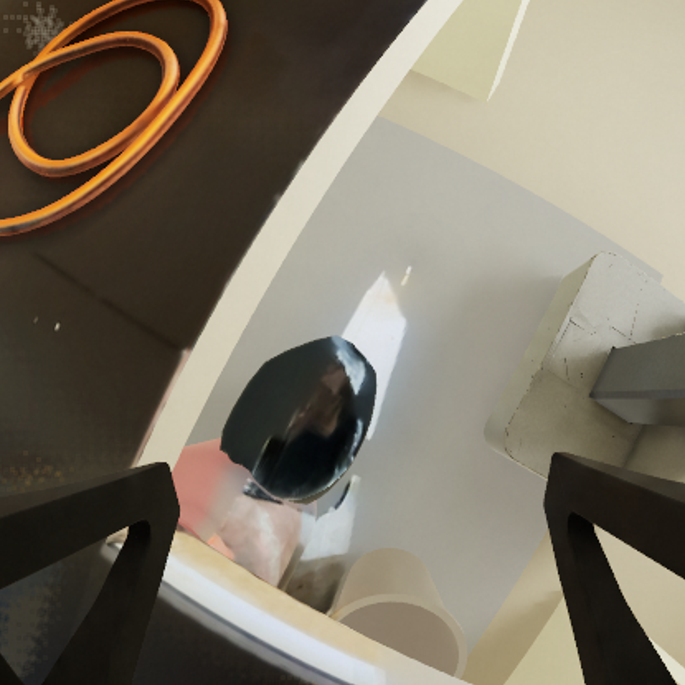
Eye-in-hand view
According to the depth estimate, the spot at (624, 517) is 5.9 centimeters from the camera.
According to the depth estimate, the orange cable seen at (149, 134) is 20.6 centimeters from the camera.
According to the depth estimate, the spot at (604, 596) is 6.8 centimeters from the camera.
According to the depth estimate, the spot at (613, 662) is 5.8 centimeters from the camera.
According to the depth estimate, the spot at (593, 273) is 89.4 centimeters from the camera.
